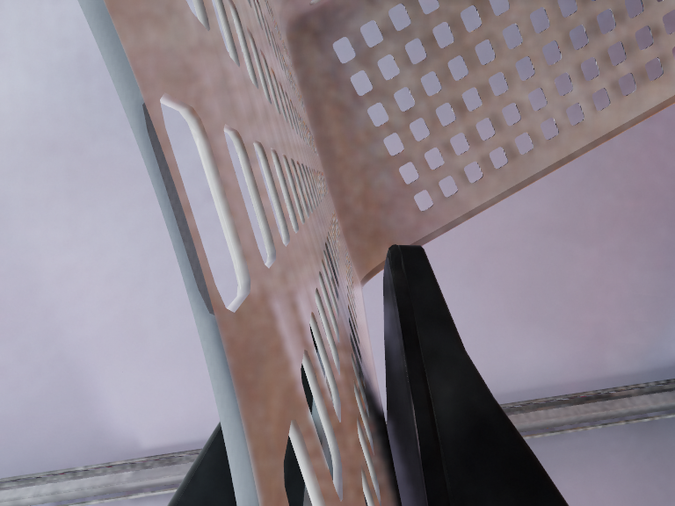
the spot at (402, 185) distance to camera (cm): 23.3
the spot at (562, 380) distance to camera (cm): 44.4
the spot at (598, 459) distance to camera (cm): 43.3
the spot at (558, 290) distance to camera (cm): 39.6
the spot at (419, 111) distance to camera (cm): 22.4
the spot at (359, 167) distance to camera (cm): 22.7
